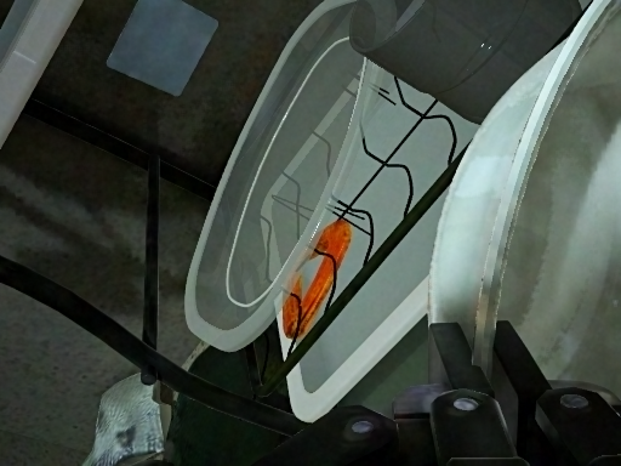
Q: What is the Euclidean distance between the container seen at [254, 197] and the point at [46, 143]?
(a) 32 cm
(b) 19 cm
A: (b)
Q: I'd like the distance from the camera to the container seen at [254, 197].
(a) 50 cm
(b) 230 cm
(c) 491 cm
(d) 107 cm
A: (a)
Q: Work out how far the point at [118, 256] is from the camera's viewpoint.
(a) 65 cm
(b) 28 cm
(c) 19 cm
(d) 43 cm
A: (a)
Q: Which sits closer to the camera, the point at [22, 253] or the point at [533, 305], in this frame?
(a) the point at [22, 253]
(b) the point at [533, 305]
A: (b)
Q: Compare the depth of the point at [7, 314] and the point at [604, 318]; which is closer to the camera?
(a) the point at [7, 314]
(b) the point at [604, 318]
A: (b)
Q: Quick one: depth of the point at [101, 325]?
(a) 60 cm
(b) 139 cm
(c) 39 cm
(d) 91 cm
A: (c)
